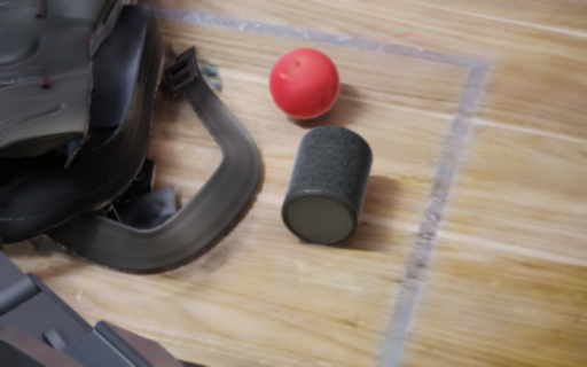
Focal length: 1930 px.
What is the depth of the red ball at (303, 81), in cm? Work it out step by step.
Actual span: about 7.6 cm
Endpoints: (278, 57), (329, 107)
Apparent span = sqrt((329 - 278)^2 + (107 - 57)^2) = 71 px
Depth = focal length * actual span / apparent span = 1930 * 7.6 / 71 = 206.6 cm
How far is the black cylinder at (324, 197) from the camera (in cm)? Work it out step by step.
Actual span: about 12.3 cm
Endpoints: (313, 244), (342, 127)
Apparent span = sqrt((342 - 313)^2 + (244 - 127)^2) = 121 px
Depth = focal length * actual span / apparent span = 1930 * 12.3 / 121 = 196.2 cm
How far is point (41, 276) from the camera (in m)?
1.948
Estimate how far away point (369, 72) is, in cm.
215.4
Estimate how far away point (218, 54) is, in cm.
218.0
